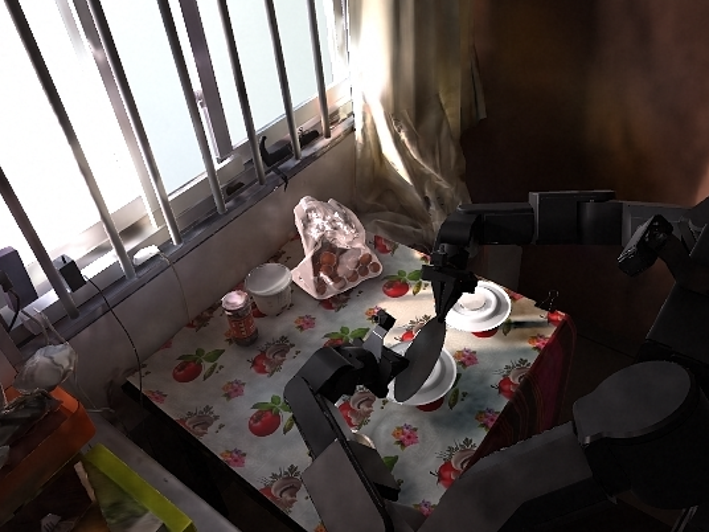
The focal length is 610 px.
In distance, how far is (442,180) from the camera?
1.793 m

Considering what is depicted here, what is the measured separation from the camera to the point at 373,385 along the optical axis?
1.027 meters

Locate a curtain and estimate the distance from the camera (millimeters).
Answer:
(393, 15), 1503 millimeters

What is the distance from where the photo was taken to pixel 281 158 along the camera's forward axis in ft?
5.666

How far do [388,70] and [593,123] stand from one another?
0.730m

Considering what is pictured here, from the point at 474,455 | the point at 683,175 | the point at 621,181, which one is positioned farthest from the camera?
the point at 621,181

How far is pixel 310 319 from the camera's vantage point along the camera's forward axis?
156.4cm

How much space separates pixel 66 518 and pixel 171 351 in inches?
20.91

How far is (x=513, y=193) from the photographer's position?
2245mm

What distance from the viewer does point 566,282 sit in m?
2.332

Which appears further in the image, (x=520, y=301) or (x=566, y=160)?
(x=566, y=160)

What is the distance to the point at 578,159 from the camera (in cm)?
199.8

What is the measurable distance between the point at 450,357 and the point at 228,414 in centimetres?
51.0

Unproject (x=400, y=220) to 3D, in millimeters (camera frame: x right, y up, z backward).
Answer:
(146, 146, -1938)

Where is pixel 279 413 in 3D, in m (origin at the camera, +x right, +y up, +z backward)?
(-0.165, -0.325, -1.352)

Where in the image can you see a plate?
[426,342]

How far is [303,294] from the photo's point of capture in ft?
5.376

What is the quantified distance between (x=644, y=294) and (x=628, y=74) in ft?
2.624

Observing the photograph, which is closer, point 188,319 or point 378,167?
point 188,319
